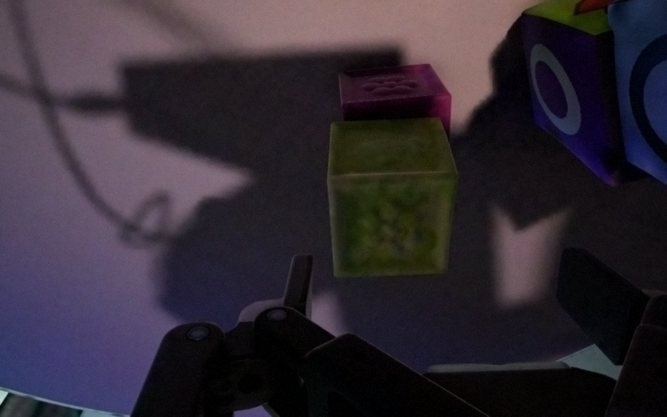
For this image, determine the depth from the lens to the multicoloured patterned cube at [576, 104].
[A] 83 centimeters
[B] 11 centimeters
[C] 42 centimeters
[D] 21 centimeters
D
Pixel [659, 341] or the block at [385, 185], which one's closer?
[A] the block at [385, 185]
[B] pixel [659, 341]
B
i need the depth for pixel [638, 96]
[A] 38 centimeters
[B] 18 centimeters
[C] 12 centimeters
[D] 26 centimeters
B
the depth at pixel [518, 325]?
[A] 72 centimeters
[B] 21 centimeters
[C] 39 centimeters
C
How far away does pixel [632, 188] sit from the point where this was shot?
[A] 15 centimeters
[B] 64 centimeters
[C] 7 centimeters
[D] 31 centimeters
D
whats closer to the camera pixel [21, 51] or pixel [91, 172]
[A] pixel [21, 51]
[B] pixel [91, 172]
A
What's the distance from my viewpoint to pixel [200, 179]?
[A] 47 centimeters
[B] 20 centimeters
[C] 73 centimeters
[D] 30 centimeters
D
